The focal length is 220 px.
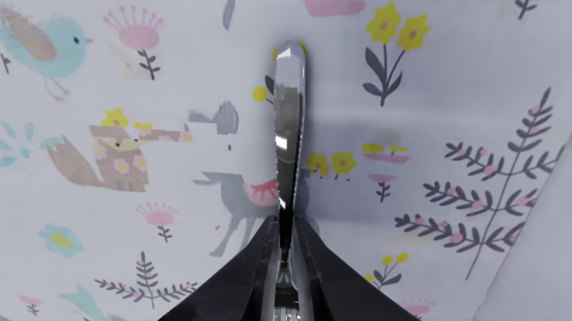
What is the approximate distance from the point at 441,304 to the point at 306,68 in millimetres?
182

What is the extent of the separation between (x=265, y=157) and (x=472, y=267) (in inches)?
5.93

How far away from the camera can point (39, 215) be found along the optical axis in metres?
0.133

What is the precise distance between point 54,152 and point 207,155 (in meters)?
0.084

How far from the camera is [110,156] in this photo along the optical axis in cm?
11.8

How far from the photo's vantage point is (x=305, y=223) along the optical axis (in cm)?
10.1

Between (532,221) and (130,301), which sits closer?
(532,221)

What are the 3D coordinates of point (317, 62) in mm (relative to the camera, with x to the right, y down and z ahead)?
(15, -45, 99)

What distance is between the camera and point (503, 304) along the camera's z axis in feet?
0.498

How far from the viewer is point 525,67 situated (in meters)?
0.098

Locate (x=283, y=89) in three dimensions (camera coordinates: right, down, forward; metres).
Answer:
(-0.001, -0.031, 0.094)

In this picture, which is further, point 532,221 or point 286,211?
point 532,221

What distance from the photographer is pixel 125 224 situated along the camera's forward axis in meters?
0.134

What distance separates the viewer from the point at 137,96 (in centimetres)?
10.7

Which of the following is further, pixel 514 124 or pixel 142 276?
pixel 142 276

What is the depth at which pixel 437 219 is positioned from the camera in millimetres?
127

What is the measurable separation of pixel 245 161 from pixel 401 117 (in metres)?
0.083

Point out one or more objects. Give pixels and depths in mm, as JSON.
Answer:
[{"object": "silver fork", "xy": [289, 60], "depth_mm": 91}]
